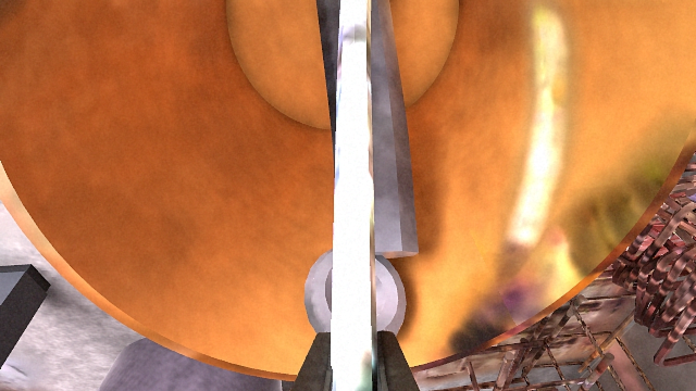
The thin white rod at (357, 337) is at a depth of 0.08 m.
Between the thin white rod at (357, 337) and the rusty rebar grid at (502, 377), the distance is 0.37 m.
From the camera's viewpoint, the farther of pixel (200, 293) and the rusty rebar grid at (502, 377) is the rusty rebar grid at (502, 377).
Measured from the camera, the closer of pixel (594, 352) and pixel (411, 95) is pixel (411, 95).
Pixel (469, 368) sits 0.37 m from the camera.
In camera coordinates, pixel (555, 101) has a depth of 0.17 m.
In camera coordinates, pixel (559, 164) has a depth of 0.16 m.
The distance between the lens and pixel (215, 314) is 0.16 m.
